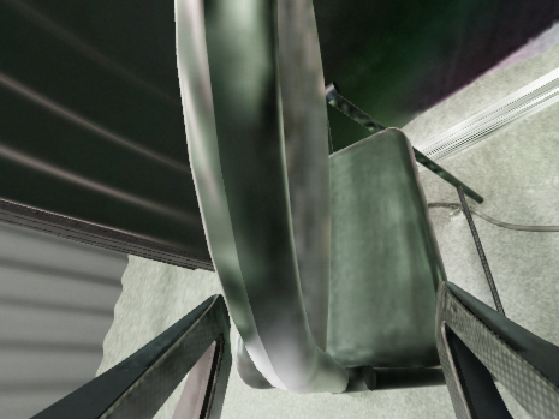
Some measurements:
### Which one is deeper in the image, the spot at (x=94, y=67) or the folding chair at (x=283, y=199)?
The spot at (x=94, y=67).

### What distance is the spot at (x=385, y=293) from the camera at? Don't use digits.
Thirty-seven centimetres.

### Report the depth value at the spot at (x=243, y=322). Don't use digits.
Eight centimetres.

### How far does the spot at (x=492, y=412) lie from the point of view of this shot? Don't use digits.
Seven centimetres.

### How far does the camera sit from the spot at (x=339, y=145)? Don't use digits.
Ninety-two centimetres.

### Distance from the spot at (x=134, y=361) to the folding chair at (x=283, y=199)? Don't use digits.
Five centimetres.

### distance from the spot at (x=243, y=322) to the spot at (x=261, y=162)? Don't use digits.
Four centimetres.

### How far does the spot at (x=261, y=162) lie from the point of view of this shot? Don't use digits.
Six centimetres.

